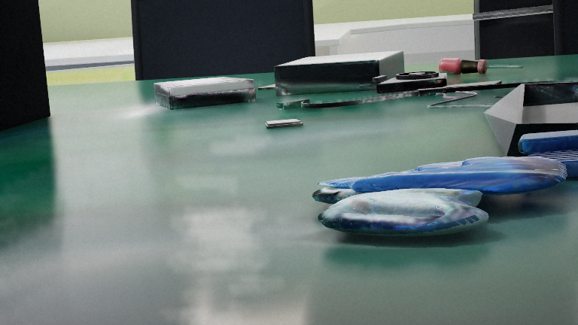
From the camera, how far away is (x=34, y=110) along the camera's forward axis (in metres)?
1.416

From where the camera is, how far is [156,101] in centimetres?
151.4

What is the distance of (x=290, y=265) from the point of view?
1.869 feet

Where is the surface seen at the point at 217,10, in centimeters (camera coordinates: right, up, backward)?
(-16.4, 34.9, -244.7)

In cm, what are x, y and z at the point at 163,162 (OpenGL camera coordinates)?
(-11.5, 0.0, -97.2)

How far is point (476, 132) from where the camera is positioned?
3.352 ft

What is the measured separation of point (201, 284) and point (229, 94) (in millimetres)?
921

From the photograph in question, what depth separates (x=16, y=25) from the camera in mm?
1371

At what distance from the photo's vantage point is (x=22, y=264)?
2.022ft

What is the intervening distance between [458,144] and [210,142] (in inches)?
10.52

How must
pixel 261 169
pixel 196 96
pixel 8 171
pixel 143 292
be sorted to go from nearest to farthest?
pixel 143 292 < pixel 261 169 < pixel 8 171 < pixel 196 96

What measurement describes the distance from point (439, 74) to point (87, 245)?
945 mm

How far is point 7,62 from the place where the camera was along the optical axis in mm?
1345

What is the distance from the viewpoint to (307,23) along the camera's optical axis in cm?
239.9

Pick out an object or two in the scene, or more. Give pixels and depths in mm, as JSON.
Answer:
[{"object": "black computer component", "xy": [412, 83], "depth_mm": 1450}, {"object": "red screwdriver", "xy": [446, 63], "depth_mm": 1647}, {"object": "silver optical disc drive", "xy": [326, 77], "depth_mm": 1507}, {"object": "blue glove", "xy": [369, 198], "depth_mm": 626}]

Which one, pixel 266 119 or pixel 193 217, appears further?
pixel 266 119

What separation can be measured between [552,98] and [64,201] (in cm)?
58.7

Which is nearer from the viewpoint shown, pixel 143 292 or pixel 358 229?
pixel 143 292
